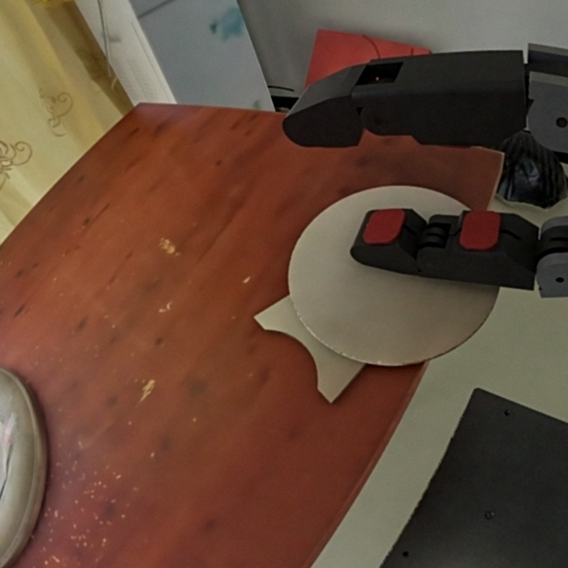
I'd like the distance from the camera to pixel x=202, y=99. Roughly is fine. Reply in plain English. That's 97 cm.
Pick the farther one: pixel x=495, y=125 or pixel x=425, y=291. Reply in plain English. I think pixel x=425, y=291.
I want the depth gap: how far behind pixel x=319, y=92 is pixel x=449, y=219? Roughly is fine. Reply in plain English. I'd say 7 cm.
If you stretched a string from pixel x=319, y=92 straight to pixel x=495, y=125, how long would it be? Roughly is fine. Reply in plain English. It comes to 10 cm.
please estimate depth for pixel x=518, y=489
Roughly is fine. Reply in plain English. Looks like 46 cm.
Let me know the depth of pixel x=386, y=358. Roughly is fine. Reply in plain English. About 28 cm.
